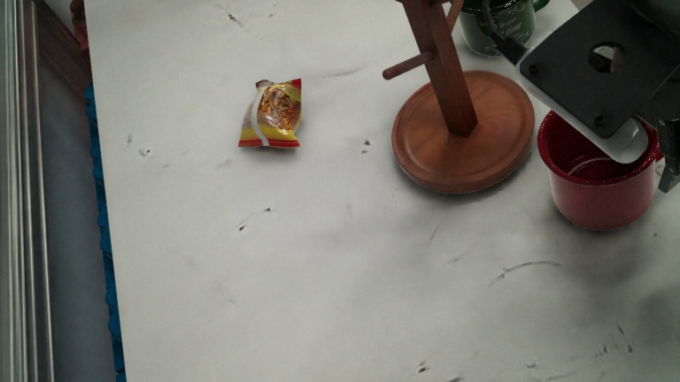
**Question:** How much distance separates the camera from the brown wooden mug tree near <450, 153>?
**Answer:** 762 mm

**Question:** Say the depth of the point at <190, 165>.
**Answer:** 896 mm

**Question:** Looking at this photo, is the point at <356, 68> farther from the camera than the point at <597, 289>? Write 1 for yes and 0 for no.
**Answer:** 1

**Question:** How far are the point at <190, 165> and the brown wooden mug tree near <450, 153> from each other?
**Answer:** 319 mm

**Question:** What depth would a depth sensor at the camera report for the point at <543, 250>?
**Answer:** 690 mm

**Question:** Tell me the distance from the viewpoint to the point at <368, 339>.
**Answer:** 698 mm

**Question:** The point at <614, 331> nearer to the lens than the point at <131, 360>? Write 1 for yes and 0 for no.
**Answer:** 1

